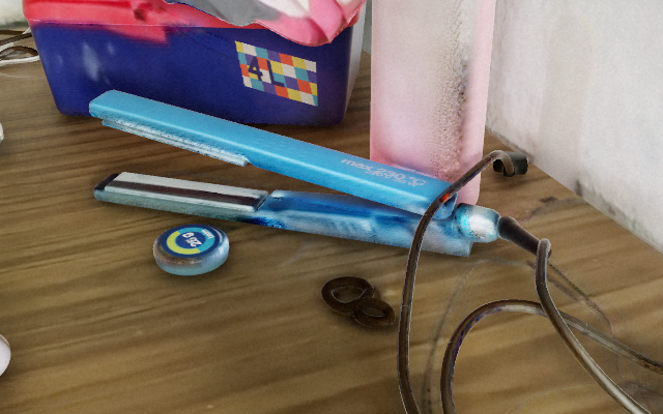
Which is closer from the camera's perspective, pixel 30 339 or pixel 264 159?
pixel 30 339

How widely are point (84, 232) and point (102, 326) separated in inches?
4.16

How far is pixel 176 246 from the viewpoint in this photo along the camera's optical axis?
476 mm

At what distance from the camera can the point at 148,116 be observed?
20.14 inches

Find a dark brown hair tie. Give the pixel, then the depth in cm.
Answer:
(385, 322), 42.3 cm

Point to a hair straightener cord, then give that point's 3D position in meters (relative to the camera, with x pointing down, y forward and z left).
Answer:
[447, 373], at (0.070, 0.343, -0.049)

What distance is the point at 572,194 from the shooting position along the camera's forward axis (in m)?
0.56

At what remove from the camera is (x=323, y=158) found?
1.622 feet

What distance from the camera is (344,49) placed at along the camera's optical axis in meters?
0.63

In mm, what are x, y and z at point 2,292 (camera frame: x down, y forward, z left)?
(48, 458, 185)

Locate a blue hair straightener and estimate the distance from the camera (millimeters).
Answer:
(391, 217), 489 millimeters

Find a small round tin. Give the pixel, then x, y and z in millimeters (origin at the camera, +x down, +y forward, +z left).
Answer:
(176, 243), at (22, 479, 91)

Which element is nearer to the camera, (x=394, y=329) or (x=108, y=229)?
(x=394, y=329)

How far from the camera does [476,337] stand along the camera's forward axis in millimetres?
418

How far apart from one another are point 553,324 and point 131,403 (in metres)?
0.20

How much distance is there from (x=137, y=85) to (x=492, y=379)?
1.311ft

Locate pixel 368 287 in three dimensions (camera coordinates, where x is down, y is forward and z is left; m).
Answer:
(0.044, 0.449, -0.020)

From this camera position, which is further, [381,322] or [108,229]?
[108,229]

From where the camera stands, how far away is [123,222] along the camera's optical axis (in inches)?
20.79

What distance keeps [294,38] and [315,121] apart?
86 mm

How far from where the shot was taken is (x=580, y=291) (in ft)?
1.49
